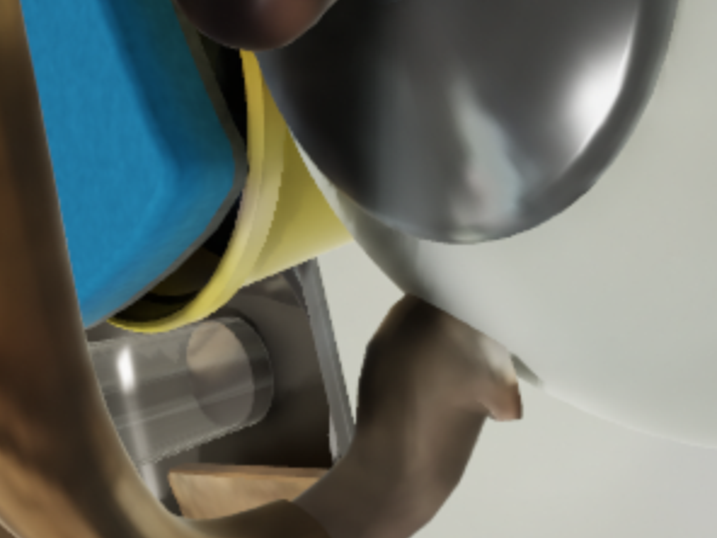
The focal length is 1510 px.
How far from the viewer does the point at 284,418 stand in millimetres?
759

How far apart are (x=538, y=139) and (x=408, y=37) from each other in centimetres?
2.5

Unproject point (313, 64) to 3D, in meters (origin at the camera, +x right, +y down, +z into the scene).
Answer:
(-0.007, -0.031, 0.229)

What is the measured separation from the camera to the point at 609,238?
209mm

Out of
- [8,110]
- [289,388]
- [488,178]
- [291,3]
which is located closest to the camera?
[8,110]

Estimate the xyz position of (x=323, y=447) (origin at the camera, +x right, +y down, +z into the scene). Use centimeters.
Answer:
(-1.7, 8.6, 74.0)

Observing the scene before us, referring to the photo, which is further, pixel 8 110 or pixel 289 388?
pixel 289 388

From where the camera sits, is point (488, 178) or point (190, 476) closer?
point (488, 178)

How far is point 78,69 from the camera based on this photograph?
0.322m

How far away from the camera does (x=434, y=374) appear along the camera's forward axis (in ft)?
0.810

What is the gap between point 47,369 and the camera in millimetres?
179

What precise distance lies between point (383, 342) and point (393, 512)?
0.029 meters

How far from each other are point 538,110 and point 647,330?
4.1cm

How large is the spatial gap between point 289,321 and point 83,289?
1.333 ft

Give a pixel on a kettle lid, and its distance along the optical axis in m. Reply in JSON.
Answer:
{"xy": [497, 78], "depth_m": 0.201}

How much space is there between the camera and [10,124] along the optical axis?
162 millimetres

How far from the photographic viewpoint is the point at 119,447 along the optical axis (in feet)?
0.654

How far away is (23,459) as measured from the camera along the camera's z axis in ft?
0.606
